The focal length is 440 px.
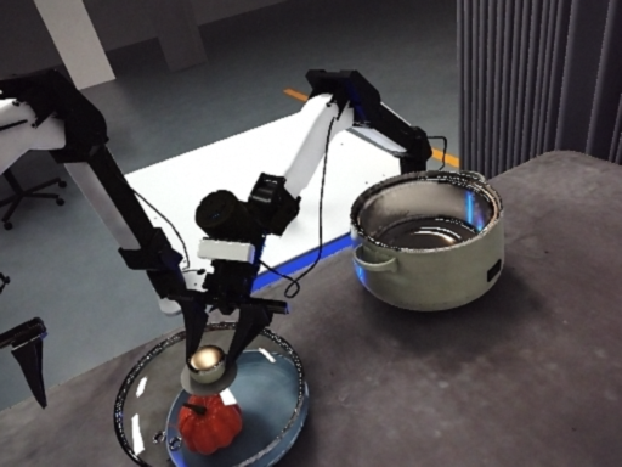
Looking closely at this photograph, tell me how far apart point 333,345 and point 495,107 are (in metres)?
1.754

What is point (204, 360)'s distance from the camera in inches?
20.95

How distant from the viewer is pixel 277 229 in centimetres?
63.5

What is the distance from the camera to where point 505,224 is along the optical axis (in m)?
0.853

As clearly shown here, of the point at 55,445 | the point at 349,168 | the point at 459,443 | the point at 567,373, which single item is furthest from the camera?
the point at 349,168

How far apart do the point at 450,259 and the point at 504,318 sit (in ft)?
0.454

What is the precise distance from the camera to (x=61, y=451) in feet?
2.058

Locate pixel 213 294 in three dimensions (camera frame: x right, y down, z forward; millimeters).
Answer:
(-128, 80, 578)

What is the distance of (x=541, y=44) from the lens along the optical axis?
1.712 meters

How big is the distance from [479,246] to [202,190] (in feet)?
2.608

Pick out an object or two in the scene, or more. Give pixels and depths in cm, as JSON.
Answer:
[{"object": "cooking pot", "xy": [444, 241], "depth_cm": 77.0}]

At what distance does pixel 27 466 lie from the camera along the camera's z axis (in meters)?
0.619

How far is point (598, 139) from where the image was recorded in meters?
1.683

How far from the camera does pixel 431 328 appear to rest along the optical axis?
2.226 feet

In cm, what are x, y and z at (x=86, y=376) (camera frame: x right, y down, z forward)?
(-37.4, 23.8, 73.9)

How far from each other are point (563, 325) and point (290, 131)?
0.489 metres

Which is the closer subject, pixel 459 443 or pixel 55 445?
pixel 459 443

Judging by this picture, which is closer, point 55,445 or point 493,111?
point 55,445
